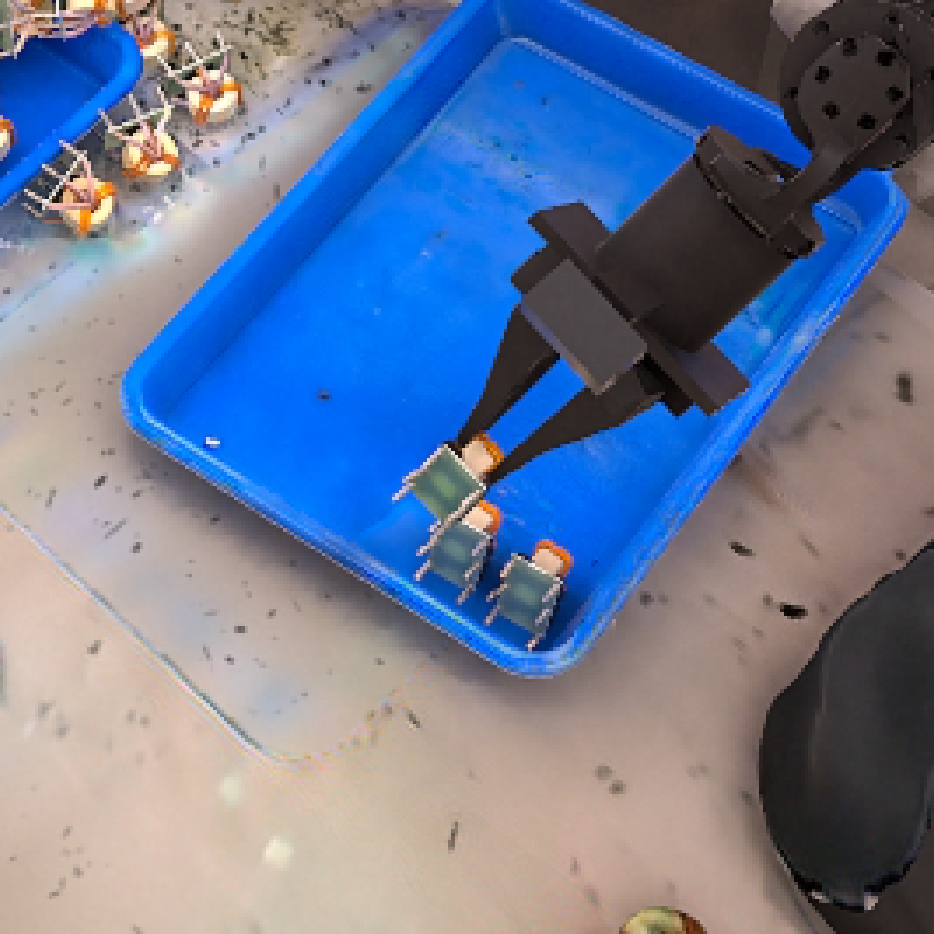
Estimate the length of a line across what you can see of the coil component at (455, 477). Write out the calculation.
Physical span ≈ 3.9 cm
Edges: (424, 506), (493, 444)
Apparent span = √((493 - 424)² + (506 - 444)²) = 93 px
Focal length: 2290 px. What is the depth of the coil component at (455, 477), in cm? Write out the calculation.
Depth = focal length · physical span / apparent span = 2290 · 3.9 / 93 = 96.0 cm
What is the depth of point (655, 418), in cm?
107.2
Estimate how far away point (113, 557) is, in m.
1.039
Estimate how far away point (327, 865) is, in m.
0.963
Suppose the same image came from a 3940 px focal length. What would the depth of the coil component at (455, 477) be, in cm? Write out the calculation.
Depth = focal length · physical span / apparent span = 3940 · 3.9 / 93 = 165.2 cm
